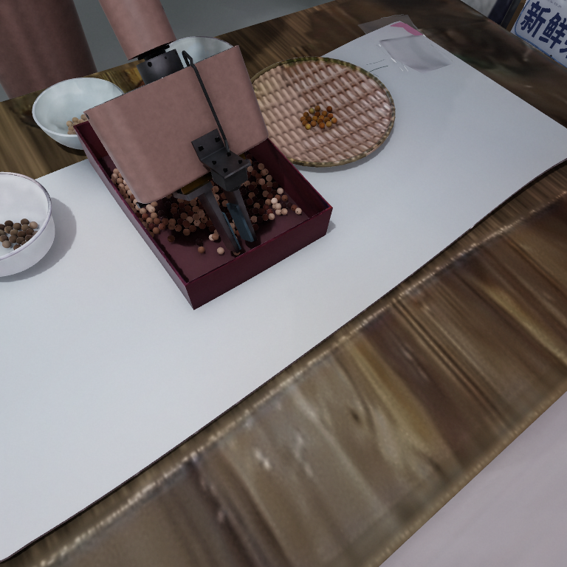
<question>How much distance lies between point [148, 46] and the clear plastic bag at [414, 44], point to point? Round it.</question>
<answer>Roughly 51 cm</answer>
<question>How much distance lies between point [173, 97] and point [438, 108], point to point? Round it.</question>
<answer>Roughly 42 cm</answer>
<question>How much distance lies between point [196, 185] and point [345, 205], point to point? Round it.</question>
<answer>Roughly 21 cm</answer>
